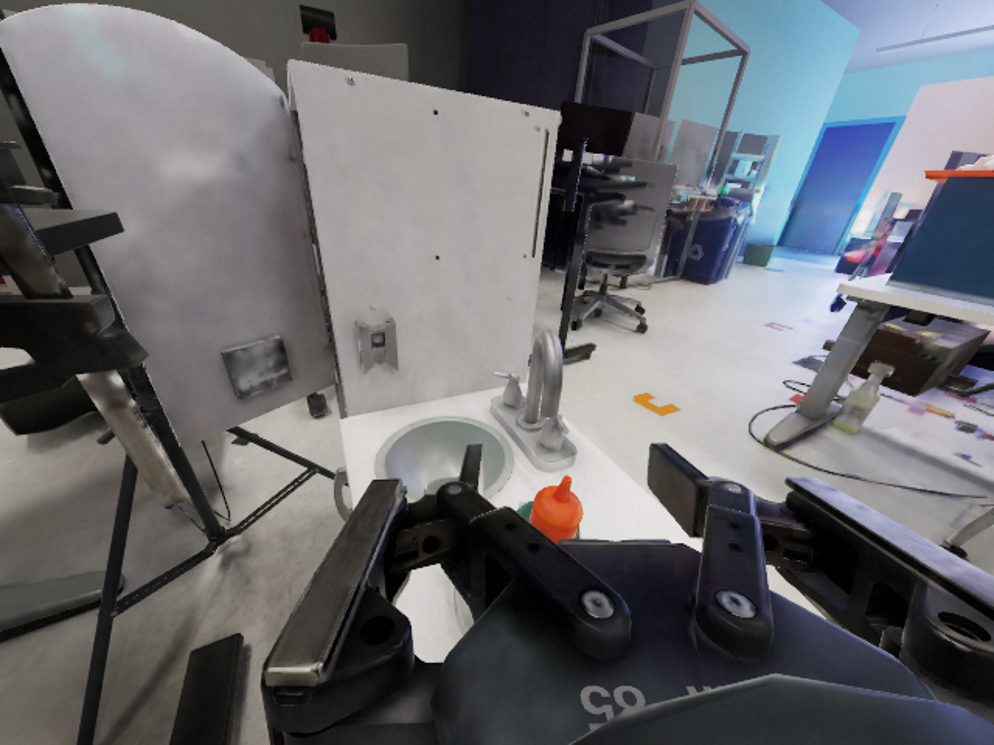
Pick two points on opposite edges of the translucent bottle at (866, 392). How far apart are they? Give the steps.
Real size ≈ 28.2 cm
Edges: (842, 429), (886, 363)
Size in pixels = √((886 − 842)² + (429 − 363)²) = 79 px
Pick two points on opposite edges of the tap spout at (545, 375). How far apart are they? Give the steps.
Real size ≈ 9.0 cm
Edges: (541, 414), (552, 329)
Size in pixels = √((552 − 541)² + (414 − 329)²) = 86 px
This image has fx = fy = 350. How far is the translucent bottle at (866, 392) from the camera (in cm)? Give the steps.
Depth = focal length × real size ÷ size in pixels = 350 × 28.2 ÷ 79 = 124.9 cm
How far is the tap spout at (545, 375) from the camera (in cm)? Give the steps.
Depth = focal length × real size ÷ size in pixels = 350 × 9.0 ÷ 86 = 36.6 cm
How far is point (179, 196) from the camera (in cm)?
43.5
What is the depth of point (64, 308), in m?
0.199
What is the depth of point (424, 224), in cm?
41.6
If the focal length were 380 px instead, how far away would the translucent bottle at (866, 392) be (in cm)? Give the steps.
Depth = focal length × real size ÷ size in pixels = 380 × 28.2 ÷ 79 = 135.6 cm
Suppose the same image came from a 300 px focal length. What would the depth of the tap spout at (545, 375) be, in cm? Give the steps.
Depth = focal length × real size ÷ size in pixels = 300 × 9.0 ÷ 86 = 31.4 cm
